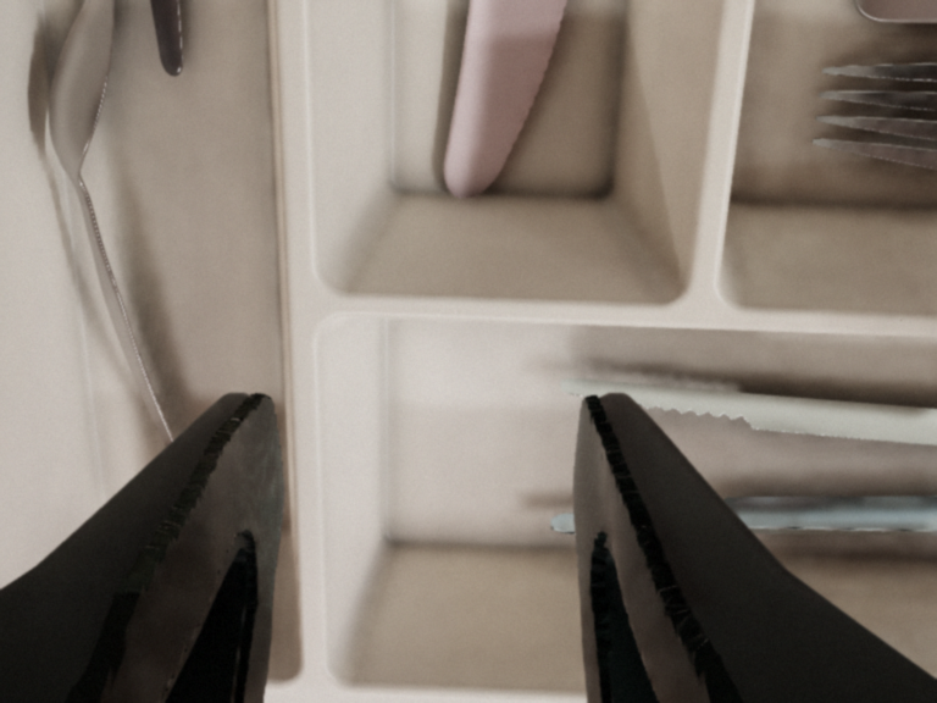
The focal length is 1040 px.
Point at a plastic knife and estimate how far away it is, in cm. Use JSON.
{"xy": [489, 97], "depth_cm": 24.0}
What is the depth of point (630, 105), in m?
0.24
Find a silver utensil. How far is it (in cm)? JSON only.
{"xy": [926, 154], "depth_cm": 23.6}
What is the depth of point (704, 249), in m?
0.21
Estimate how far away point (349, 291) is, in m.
0.21
